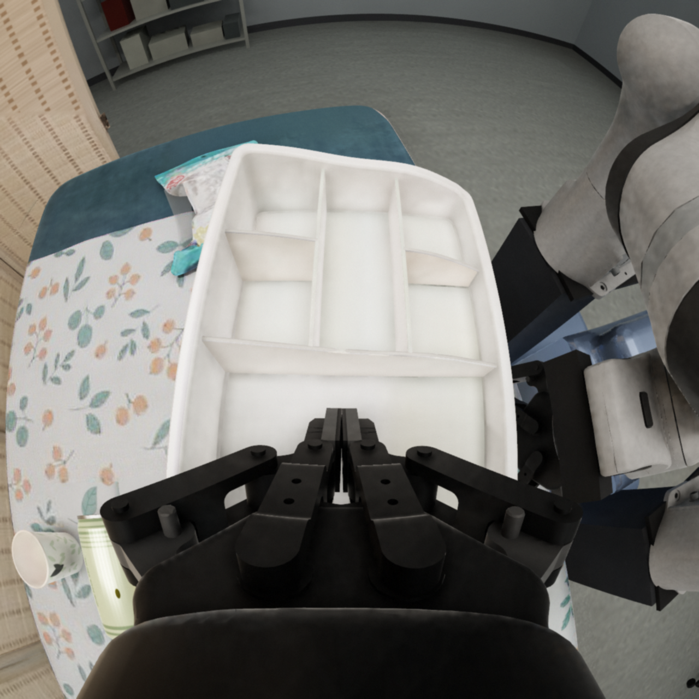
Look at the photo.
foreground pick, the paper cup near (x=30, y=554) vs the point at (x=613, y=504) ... the paper cup near (x=30, y=554)
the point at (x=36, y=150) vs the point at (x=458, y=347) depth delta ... 0.276 metres
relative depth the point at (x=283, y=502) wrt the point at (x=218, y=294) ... -0.087 metres
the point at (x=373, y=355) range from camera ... 0.157 metres
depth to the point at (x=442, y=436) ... 0.180 metres
